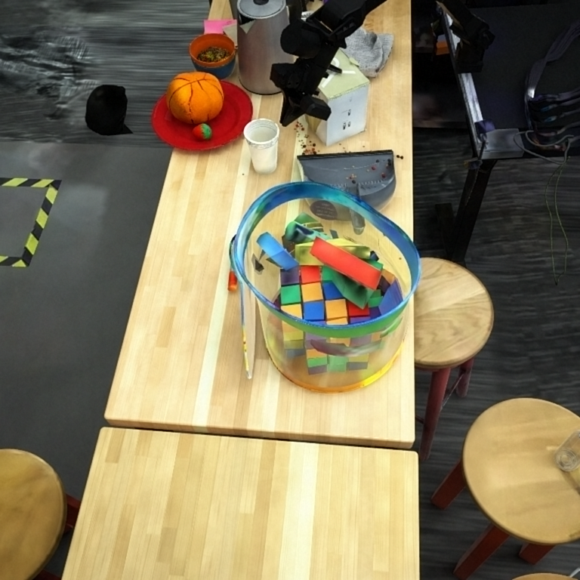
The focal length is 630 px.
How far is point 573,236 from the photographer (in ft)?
8.386

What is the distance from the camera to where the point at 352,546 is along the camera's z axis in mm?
1072

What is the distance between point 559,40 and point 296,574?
1546mm

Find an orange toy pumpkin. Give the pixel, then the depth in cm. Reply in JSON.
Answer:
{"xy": [198, 100], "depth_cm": 153.5}

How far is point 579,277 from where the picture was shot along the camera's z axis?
2450mm

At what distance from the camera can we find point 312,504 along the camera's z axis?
1.111 metres

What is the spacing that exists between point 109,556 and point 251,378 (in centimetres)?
40.0

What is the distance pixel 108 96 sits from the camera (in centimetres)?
284.3

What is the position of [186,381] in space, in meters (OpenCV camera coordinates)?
(-0.205, 0.180, 1.244)

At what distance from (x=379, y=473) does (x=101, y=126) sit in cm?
240.6

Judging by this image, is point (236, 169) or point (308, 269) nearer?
point (308, 269)

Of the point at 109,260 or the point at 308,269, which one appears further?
the point at 109,260

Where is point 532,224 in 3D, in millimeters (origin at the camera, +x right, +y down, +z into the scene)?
(1002, -270, 2601)

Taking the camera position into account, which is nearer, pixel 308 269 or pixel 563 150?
pixel 308 269

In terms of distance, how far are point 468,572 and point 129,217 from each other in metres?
1.907

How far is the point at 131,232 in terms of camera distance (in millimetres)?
2708

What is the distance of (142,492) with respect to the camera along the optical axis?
1.135 meters

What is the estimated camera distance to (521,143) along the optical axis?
1.578 meters

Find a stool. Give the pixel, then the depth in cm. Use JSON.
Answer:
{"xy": [519, 467], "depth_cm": 144.0}
